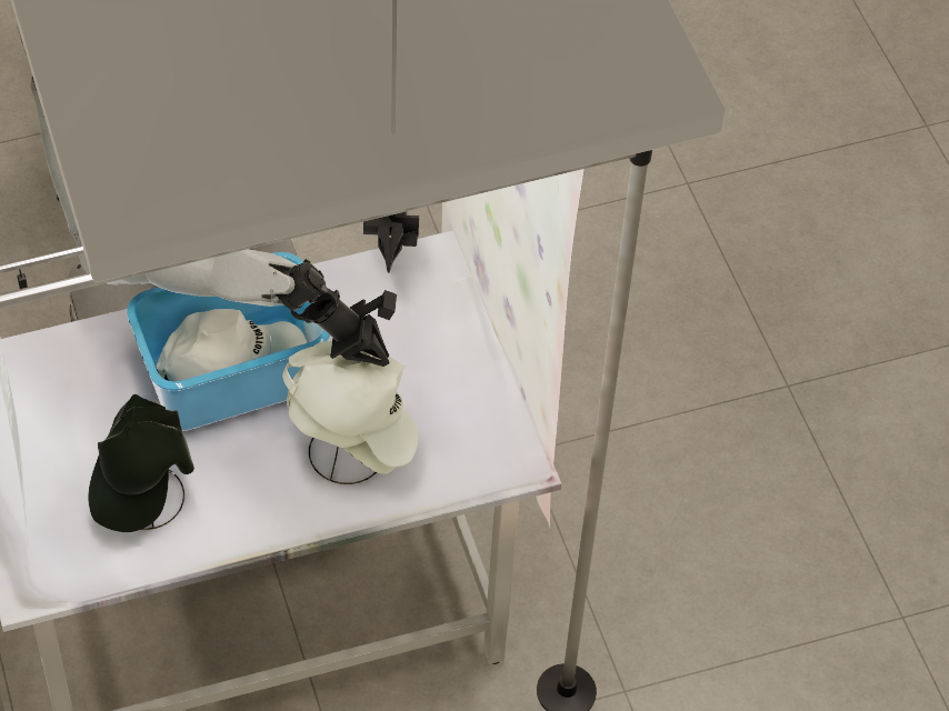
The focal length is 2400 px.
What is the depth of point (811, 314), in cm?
537.1
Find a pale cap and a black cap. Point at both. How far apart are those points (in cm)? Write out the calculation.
Pale cap: at (356, 409), depth ≈ 409.6 cm
Black cap: at (151, 431), depth ≈ 408.9 cm
Difference in the image plane ≈ 35.0 cm
Depth difference = 409.6 − 408.9 = 0.7 cm
Distance = √(difference in the image plane² + depth difference²) = √(35.0² + 0.7²) = 35.0 cm
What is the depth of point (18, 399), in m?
4.432
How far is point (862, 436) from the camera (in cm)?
517.5
